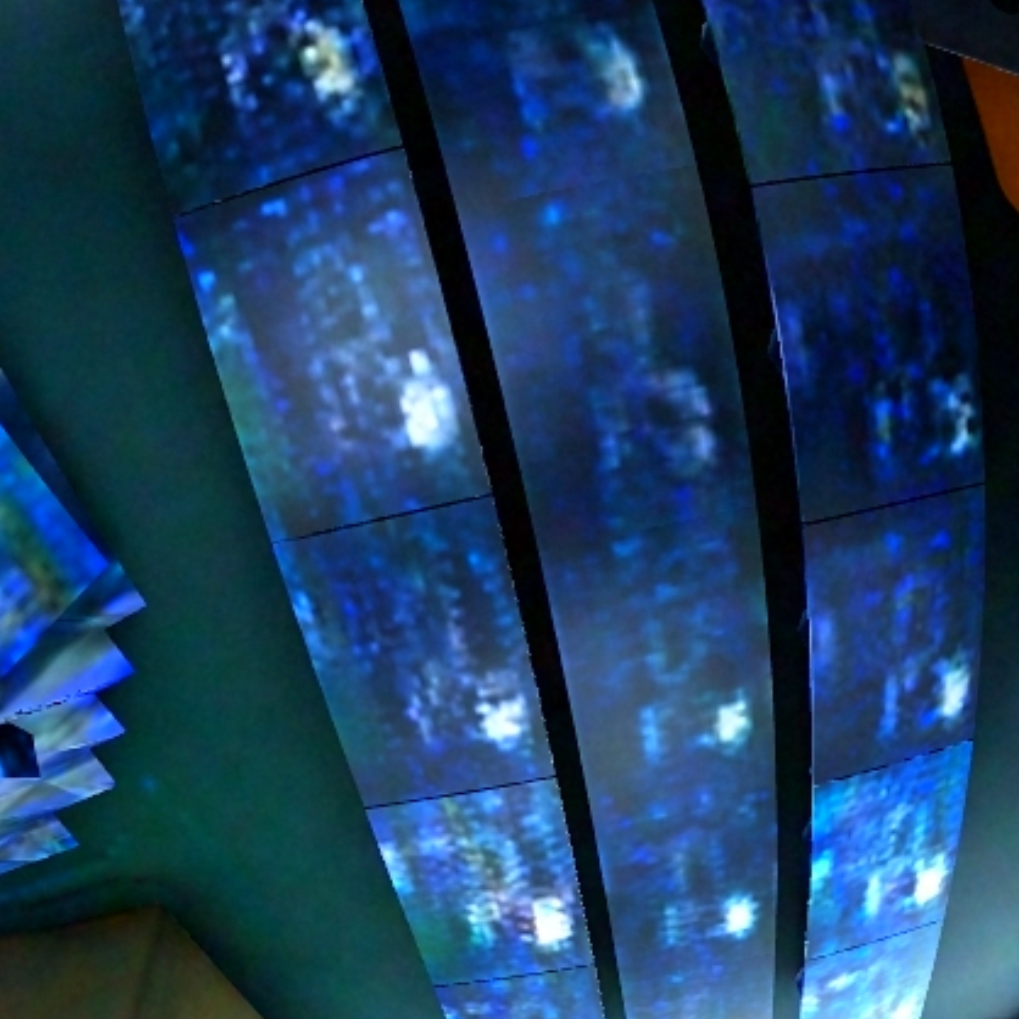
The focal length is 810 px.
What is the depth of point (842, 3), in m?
0.069
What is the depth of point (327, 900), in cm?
13.6
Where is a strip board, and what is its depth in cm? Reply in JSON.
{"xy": [883, 705], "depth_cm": 10.0}
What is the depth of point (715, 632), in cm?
9.8
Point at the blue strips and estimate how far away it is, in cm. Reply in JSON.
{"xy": [647, 532], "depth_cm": 9.4}
